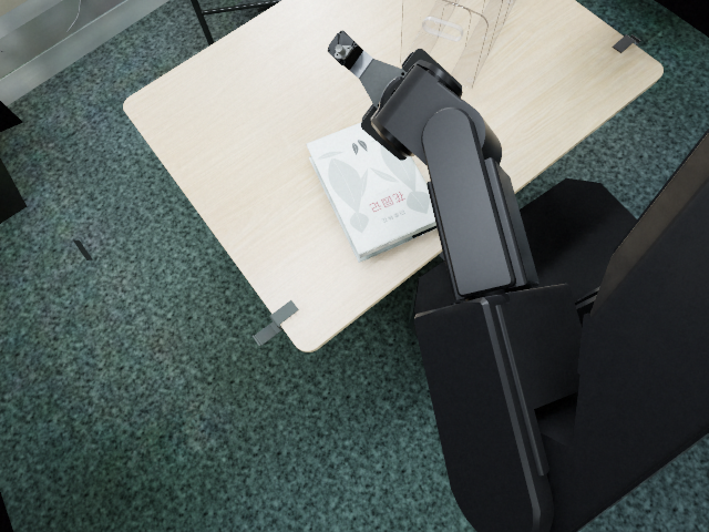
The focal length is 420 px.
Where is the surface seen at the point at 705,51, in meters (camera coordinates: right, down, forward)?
(1.254, -0.767, 1.508)

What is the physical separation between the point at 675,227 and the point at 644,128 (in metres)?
1.547

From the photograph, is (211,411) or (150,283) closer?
(211,411)

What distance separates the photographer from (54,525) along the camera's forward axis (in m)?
1.160

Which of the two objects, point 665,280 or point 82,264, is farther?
point 82,264

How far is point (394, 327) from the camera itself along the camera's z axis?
1.271m

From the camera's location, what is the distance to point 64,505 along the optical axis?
117.4 cm

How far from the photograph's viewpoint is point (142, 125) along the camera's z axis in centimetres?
77.4

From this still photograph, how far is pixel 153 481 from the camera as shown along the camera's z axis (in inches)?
46.44

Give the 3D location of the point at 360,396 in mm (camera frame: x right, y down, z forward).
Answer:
(18, 375, 1216)

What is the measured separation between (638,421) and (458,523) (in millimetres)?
1069

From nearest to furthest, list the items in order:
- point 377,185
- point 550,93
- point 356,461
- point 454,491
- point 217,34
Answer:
1. point 454,491
2. point 377,185
3. point 550,93
4. point 356,461
5. point 217,34

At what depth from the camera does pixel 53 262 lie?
140.8 cm

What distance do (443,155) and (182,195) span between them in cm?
131.4

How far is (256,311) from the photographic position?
1.312 meters

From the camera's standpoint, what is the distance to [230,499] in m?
1.154

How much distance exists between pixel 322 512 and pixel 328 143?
968mm

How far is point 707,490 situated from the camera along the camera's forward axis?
1.092 metres

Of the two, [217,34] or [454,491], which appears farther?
[217,34]

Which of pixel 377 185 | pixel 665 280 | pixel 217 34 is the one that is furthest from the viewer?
pixel 217 34

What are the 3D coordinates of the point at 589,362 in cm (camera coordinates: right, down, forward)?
(13.5, 5.5, 24.1)

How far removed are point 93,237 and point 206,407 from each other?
0.706 meters

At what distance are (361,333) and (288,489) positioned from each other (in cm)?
47.1
